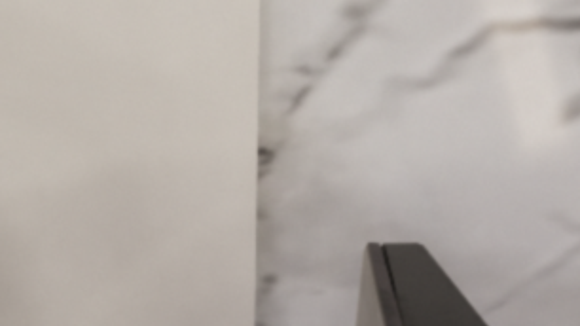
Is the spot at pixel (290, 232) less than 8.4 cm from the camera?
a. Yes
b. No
b.
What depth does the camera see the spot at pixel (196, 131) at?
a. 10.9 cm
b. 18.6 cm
a.
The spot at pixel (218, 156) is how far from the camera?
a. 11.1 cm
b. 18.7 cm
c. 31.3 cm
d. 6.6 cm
a.
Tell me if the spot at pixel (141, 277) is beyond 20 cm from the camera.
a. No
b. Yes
a.
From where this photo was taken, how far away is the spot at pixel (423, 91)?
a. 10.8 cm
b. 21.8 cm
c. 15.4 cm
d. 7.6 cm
a.
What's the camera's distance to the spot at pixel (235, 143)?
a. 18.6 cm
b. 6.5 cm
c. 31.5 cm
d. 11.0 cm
d.
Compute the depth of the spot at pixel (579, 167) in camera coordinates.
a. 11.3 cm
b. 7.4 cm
a.
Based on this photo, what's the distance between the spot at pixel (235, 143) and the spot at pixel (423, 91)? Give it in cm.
2.0 cm.
